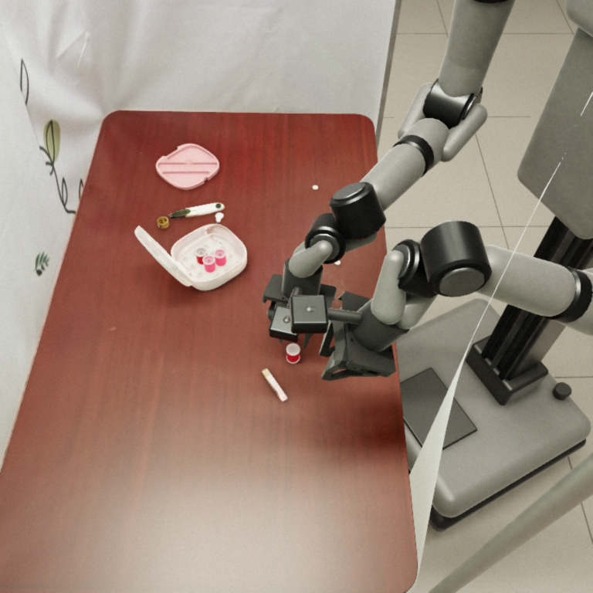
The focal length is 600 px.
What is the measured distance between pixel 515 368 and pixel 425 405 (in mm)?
239

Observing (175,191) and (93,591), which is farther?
(175,191)

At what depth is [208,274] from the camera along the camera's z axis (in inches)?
42.90

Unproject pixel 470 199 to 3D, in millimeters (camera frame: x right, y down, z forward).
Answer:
(644, -358, 2224)

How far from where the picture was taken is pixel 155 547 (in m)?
0.826

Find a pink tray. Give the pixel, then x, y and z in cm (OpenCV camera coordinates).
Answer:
[183, 174], at (-23.2, -25.1, 123.5)

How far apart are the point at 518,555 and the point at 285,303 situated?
1.077 m

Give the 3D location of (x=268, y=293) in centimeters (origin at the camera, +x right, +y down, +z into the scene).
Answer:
(-4.2, -0.4, 89.1)

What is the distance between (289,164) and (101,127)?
0.429 metres

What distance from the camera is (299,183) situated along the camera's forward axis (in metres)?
1.227

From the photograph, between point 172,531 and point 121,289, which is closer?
point 172,531

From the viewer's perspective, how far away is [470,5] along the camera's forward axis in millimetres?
794

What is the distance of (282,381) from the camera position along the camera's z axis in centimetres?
97.3

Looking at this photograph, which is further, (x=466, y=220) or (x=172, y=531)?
(x=466, y=220)

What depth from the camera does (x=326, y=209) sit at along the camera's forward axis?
118.7cm

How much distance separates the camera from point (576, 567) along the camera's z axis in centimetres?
150.7

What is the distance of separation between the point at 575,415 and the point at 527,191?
3.335 ft

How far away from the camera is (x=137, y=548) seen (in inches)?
32.50
